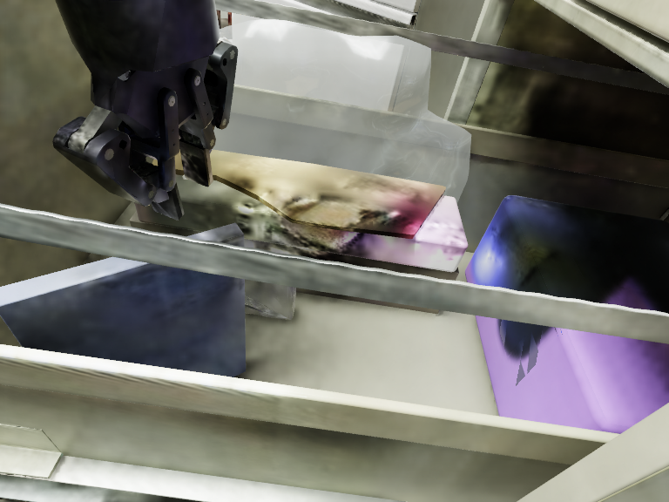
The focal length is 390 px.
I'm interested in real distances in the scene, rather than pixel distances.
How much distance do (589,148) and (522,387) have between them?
0.875 ft

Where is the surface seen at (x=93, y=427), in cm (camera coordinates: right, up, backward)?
(-12.9, -9.4, -20.9)

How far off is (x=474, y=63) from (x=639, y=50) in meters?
0.248

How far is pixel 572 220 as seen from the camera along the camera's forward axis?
0.388 m

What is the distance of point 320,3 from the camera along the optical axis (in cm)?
66.6

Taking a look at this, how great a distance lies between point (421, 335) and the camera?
1.358ft

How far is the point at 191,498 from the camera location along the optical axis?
0.236 metres

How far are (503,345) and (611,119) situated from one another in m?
0.267

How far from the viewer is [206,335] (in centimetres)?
28.7

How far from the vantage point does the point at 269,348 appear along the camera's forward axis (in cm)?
37.6

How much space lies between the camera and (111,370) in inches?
6.49

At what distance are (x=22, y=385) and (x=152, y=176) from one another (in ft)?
0.425

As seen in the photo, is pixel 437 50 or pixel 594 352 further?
pixel 437 50

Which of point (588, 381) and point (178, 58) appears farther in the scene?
point (588, 381)

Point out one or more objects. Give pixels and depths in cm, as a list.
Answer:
- flat tan rectangular panel [323, 200]: 36.6 cm

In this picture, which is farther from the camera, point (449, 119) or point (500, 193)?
point (500, 193)

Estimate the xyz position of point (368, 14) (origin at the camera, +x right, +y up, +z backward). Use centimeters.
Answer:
(5.4, 38.0, -62.8)

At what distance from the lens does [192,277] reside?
0.241 meters
